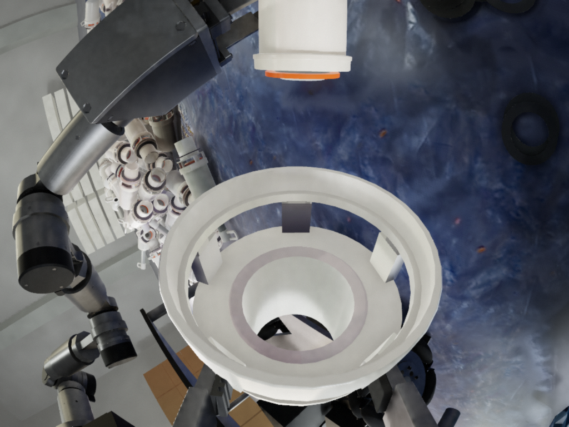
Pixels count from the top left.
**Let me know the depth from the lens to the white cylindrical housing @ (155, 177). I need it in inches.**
About 31.4 inches.

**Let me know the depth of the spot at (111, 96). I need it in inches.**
About 4.0 inches.

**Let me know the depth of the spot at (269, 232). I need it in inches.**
About 4.7 inches.

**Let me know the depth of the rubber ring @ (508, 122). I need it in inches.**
About 7.3 inches.

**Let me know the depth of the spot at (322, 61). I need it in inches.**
About 6.5 inches.

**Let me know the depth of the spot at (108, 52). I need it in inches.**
About 3.7 inches.

